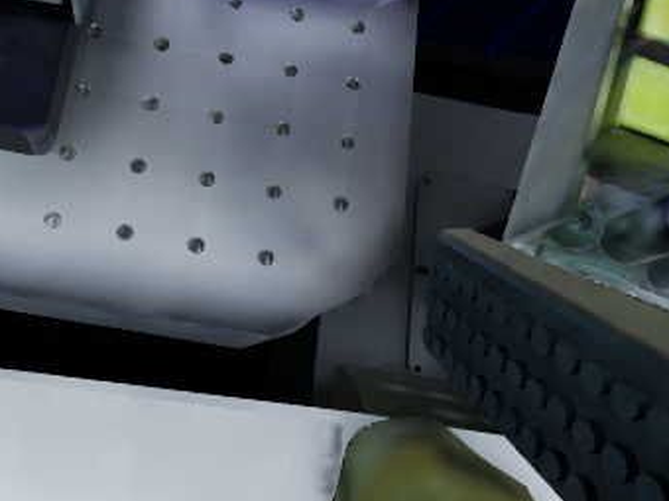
Tell me the distance from the viewpoint to the spot at column 168, row 409. In centimeters, please.
Answer: 20.5
Which would the camera see as farther away: the spot at column 471, row 50 or the spot at column 380, row 201?
Answer: spot at column 471, row 50
Please compare the spot at column 182, row 103 and the spot at column 599, row 103 and say which is nearer to the camera.
Answer: spot at column 599, row 103
Need depth of the spot at column 235, row 409 from the camera. In centimeters, please.
Answer: 21.4
how far between the spot at column 599, row 103 and the spot at column 471, row 50
In centimeters, please.
Answer: 99.2
How far into the scene is the spot at column 40, row 460, counting from the camera? In centimeters, please.
Answer: 18.7
Between the spot at column 182, row 103 and the spot at column 235, row 409, how far is it? In centimeters, please.
Answer: 11.6
